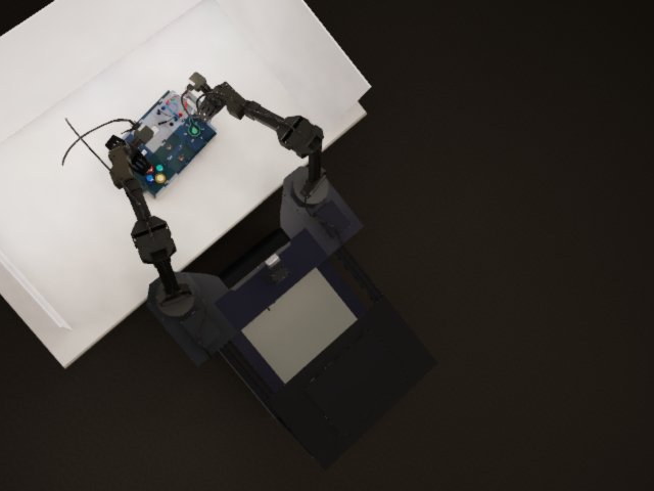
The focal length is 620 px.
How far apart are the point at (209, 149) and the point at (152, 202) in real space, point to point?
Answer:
roughly 28 cm
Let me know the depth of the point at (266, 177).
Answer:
roughly 225 cm
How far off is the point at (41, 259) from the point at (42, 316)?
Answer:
roughly 19 cm
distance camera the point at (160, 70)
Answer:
roughly 218 cm
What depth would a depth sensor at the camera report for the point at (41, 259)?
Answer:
roughly 203 cm
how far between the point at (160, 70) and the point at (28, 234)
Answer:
roughly 73 cm
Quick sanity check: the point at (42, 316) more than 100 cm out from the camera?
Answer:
yes
